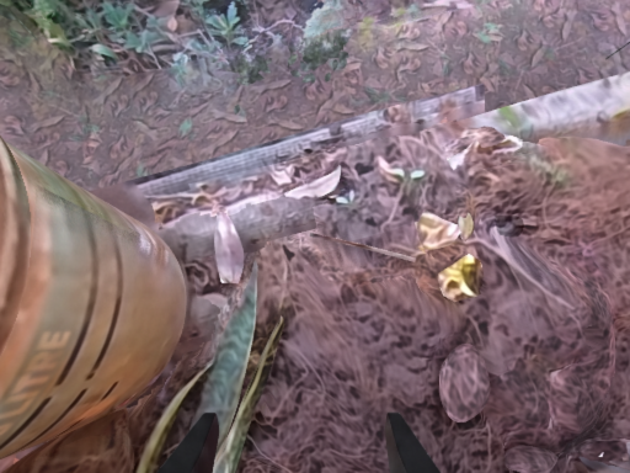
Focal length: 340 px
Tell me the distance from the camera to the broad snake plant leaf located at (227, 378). The distance between the lens and the broad snake plant leaf located at (227, 378) is 26.5 centimeters.
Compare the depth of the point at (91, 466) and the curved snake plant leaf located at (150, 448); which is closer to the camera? Checking the point at (91, 466) against the curved snake plant leaf located at (150, 448), the one with less depth is the point at (91, 466).
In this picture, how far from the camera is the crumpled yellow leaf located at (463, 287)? In this image, the depth of the crumpled yellow leaf located at (463, 287) is roughly 25.8 centimeters.
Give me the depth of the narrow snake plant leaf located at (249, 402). The narrow snake plant leaf located at (249, 402) appears at a camera distance of 24.8 centimeters.
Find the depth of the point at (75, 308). The distance from the camera to the point at (75, 308) is 16.2 centimeters.
